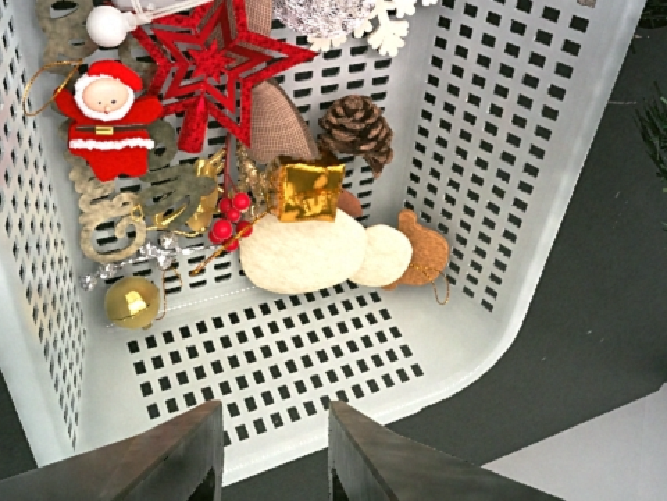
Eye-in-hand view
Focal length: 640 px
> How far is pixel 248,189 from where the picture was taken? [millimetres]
345
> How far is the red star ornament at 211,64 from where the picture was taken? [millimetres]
284
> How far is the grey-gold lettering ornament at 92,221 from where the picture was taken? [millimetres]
316
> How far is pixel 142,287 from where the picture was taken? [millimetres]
338
